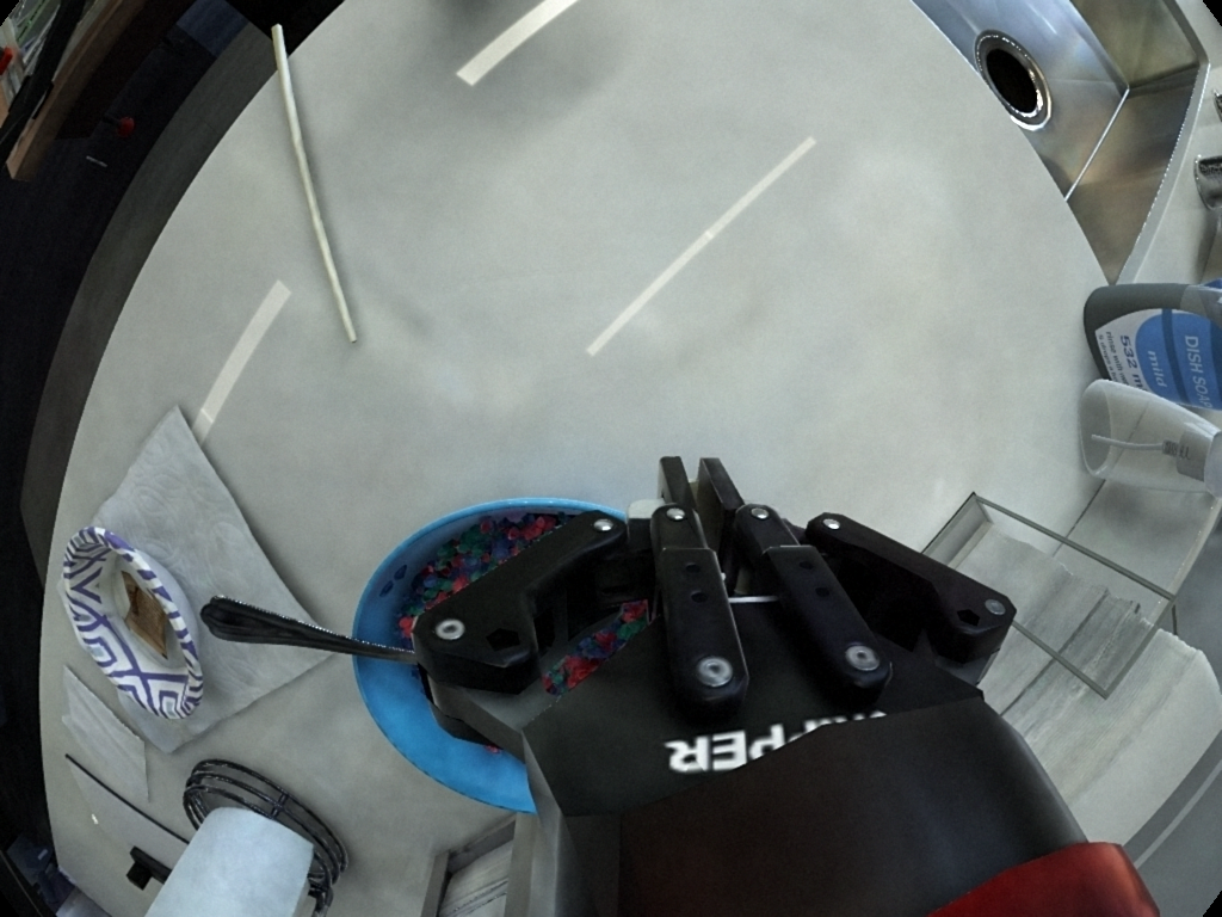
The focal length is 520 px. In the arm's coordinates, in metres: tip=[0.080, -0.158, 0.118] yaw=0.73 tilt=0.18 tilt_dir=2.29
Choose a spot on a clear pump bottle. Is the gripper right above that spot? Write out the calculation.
Clear pump bottle: pixel (1160, 437)
Spot straight below the gripper: (656, 441)
Error right in the picture ~ 0.306 m
Error up in the picture ~ 0.028 m
Picture right, in the arm's axes = (cos(yaw), sin(yaw)) = (cos(0.73), sin(0.73)) = (0.745, 0.667)
Picture up, in the arm's axes = (-sin(yaw), cos(yaw)) = (-0.667, 0.745)
Move = error right * picture right + error up * picture up = 0.306 * (0.745, 0.667) + 0.028 * (-0.667, 0.745) = (0.209, 0.225) m
Target = tip + move = (0.080, -0.158) + (0.209, 0.225) = (0.289, 0.067) m
Length of the move = sqrt(0.209**2 + 0.225**2) = 0.307 m
Lined up (within 0.02 m)? 0.307 >= 0.02, so no
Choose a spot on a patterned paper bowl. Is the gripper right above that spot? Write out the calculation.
Patterned paper bowl: pixel (150, 684)
Spot straight below the gripper: (656, 441)
Error right in the picture ~ -0.365 m
Error up in the picture ~ -0.187 m
Picture right, in the arm's axes = (cos(yaw), sin(yaw)) = (cos(0.73), sin(0.73)) = (0.745, 0.667)
Picture up, in the arm's axes = (-sin(yaw), cos(yaw)) = (-0.667, 0.745)
Move = error right * picture right + error up * picture up = -0.365 * (0.745, 0.667) + (-0.187) * (-0.667, 0.745) = (-0.147, -0.383) m
Target = tip + move = (0.080, -0.158) + (-0.147, -0.383) = (-0.067, -0.541) m
Length of the move = sqrt((-0.147)**2 + (-0.383)**2) = 0.410 m
Lined up (within 0.02 m)? 0.410 >= 0.02, so no
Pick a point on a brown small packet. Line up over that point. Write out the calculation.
Brown small packet: pixel (152, 623)
Spot straight below the gripper: (656, 441)
Error right in the picture ~ -0.347 m
Error up in the picture ~ -0.135 m
Picture right, in the arm's axes = (cos(yaw), sin(yaw)) = (cos(0.73), sin(0.73)) = (0.745, 0.667)
Picture up, in the arm's axes = (-sin(yaw), cos(yaw)) = (-0.667, 0.745)
Move = error right * picture right + error up * picture up = -0.347 * (0.745, 0.667) + (-0.135) * (-0.667, 0.745) = (-0.168, -0.332) m
Target = tip + move = (0.080, -0.158) + (-0.168, -0.332) = (-0.088, -0.490) m
Length of the move = sqrt((-0.168)**2 + (-0.332)**2) = 0.372 m
Lined up to begin with (within 0.02 m)? 0.372 >= 0.02, so no
